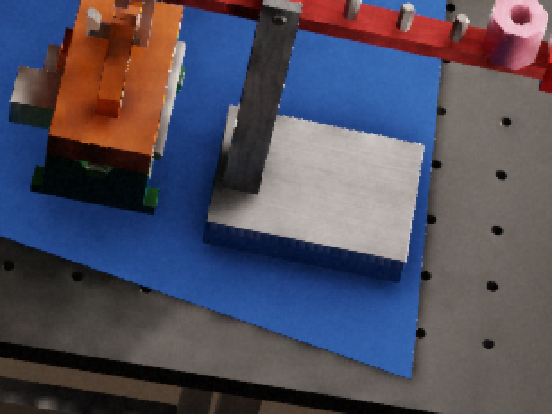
<question>Report the depth value at the orange block at pixel (122, 88). (in m) Round it. Just the number.</question>
<answer>1.4</answer>
<question>What's the depth to the poise at pixel (515, 29)? (in m) Round it. Just the number.</question>
<answer>1.3</answer>
<question>Report the depth value at the steelyard at pixel (287, 189). (in m) Round it. Just the number.</question>
<answer>1.4</answer>
<question>I want to know how far the poise at pixel (515, 29) is from the spot at (481, 95). (in m) Round it. Just the number.</question>
<answer>0.2</answer>
<question>From this vantage point, how far off is the spot at (29, 246)? (in m) Round it. Just the number.</question>
<answer>1.4</answer>
<question>0.6 meters — is the spot at (151, 230) closer than that to the camera? Write 1 for yes and 0 for no.</question>
<answer>0</answer>
<question>Give me the range from the camera to the spot at (481, 95). (in m) Round it. Just the number.</question>
<answer>1.5</answer>
